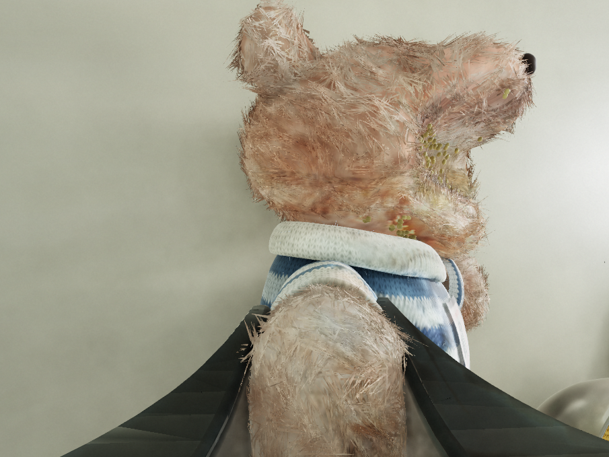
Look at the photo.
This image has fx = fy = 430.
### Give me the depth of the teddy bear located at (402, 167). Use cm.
14.0

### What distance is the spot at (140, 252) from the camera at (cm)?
20.6

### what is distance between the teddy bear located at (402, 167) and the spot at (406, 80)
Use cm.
3.1

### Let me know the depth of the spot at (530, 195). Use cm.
32.8

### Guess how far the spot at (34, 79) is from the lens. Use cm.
19.3

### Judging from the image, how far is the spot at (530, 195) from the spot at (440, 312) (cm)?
23.4

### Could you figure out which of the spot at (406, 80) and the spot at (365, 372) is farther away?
spot at (406, 80)

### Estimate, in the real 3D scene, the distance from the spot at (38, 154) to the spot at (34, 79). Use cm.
3.5

